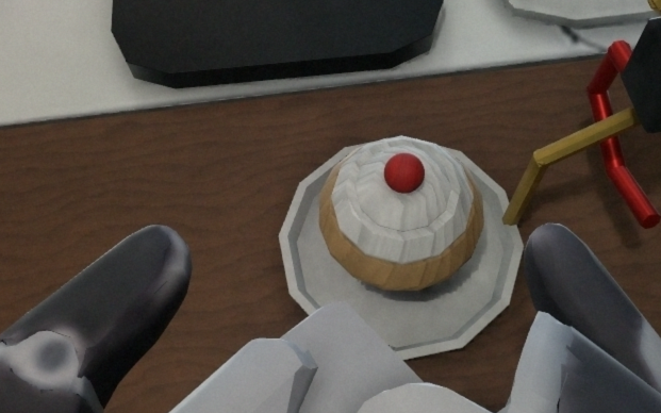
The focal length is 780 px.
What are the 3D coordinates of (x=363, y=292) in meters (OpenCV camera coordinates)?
(0.010, 0.027, 0.248)

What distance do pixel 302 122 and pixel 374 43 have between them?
0.04 m

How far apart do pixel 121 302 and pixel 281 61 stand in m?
0.19

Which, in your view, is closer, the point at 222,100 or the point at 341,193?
the point at 341,193

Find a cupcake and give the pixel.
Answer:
(379,187)

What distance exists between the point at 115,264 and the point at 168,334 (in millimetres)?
149

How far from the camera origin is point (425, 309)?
24.4 cm

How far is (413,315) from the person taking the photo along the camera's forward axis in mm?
244

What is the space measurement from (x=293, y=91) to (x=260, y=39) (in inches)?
0.86

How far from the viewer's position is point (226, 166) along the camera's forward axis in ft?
0.90

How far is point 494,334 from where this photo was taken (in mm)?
243

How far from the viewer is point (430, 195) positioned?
210 millimetres

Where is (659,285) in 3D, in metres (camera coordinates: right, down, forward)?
(0.104, 0.025, 0.248)

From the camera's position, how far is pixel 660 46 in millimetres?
181

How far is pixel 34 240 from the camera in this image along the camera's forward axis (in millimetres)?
264

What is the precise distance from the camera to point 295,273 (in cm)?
24.7

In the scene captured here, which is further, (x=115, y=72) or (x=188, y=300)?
(x=115, y=72)

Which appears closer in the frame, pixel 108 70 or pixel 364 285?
pixel 364 285
